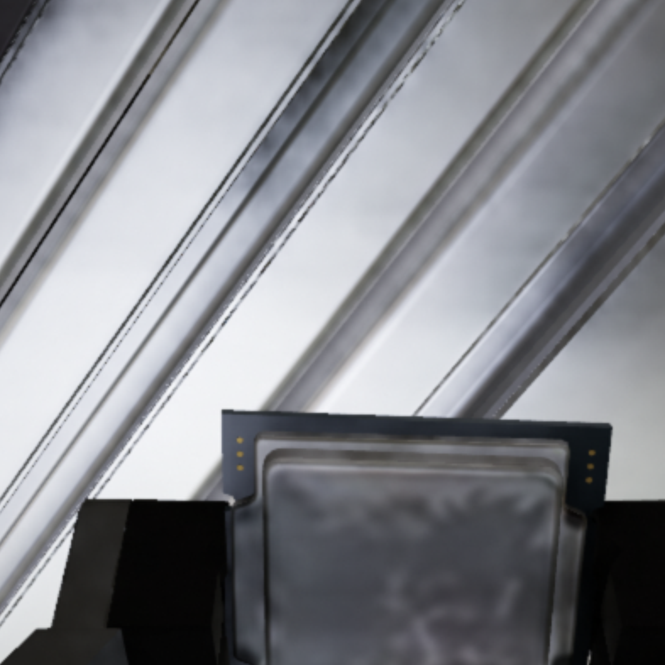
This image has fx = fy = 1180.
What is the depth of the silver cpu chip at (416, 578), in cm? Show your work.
Physical size ≈ 3.7 cm
Edges: (228, 572), (595, 585)
Size in pixels = √((595 − 228)² + (585 − 572)²) = 367 px
Distance = focal length × physical size / size in pixels = 1180 × 3.7 / 367 = 11.9 cm
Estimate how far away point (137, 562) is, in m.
0.11
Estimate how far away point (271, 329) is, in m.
0.16
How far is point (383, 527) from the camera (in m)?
0.11
